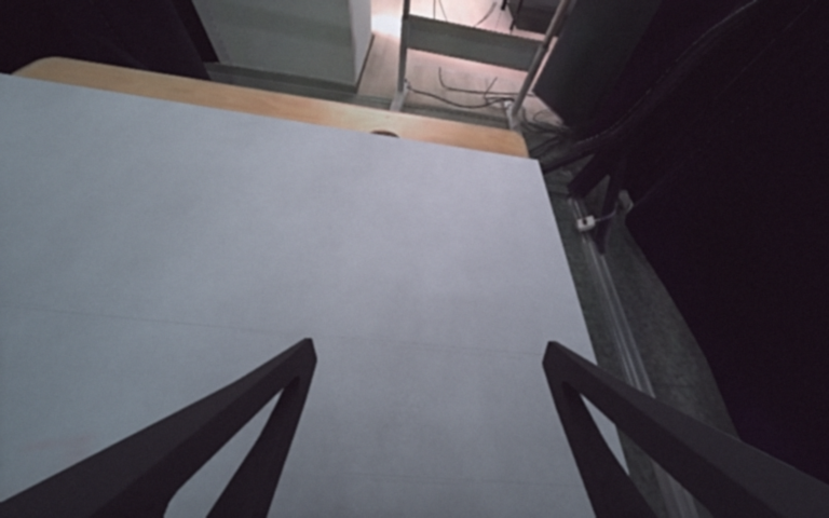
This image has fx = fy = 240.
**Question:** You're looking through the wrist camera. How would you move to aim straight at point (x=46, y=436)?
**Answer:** Correction is 25.3 centimetres to the left and 9.7 centimetres down.

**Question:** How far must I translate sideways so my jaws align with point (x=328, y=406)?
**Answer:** Maybe 7.5 centimetres to the left.

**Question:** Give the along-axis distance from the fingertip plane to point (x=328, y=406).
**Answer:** 4.1 centimetres more.

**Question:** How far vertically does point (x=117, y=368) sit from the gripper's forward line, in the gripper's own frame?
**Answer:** Offset is 7.6 centimetres down.

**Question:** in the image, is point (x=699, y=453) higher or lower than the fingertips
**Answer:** In the image, point (x=699, y=453) appears lower than the fingertips.

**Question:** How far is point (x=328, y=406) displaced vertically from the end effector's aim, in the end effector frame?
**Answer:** Go 10.7 centimetres down.

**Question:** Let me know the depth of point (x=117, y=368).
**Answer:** Roughly 18.7 centimetres.

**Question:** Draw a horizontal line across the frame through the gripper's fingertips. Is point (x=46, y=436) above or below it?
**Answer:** Point (x=46, y=436) appears below the gripper's fingertips in the frame.

